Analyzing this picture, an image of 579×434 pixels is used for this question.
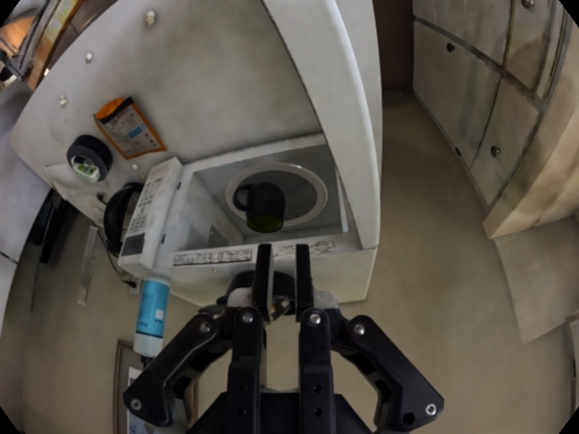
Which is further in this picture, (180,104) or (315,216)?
(315,216)

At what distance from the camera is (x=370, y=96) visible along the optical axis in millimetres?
442

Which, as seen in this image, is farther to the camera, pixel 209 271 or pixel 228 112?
pixel 228 112

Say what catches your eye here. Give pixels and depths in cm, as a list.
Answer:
- blue white bottle [151, 342]: 37.1 cm
- orange packet [127, 132]: 45.0 cm
- black mug [265, 195]: 53.6 cm

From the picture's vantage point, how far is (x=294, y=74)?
0.406 m

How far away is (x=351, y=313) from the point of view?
62.2 cm

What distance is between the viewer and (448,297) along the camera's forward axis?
0.555 m

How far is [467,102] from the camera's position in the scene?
0.589m

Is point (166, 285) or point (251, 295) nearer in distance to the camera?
point (251, 295)

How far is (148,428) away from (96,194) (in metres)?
0.905

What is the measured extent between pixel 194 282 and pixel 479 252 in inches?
32.27

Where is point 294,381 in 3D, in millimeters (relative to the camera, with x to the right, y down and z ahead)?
(14, 459, 555)

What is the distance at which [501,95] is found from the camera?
0.405 m

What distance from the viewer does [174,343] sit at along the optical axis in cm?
8.1

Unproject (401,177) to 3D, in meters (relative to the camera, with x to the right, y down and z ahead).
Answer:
(0.419, -0.148, 0.817)

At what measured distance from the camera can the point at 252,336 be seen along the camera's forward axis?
8.6cm

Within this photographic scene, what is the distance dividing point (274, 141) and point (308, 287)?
49.7 cm

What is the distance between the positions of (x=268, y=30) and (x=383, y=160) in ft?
2.284
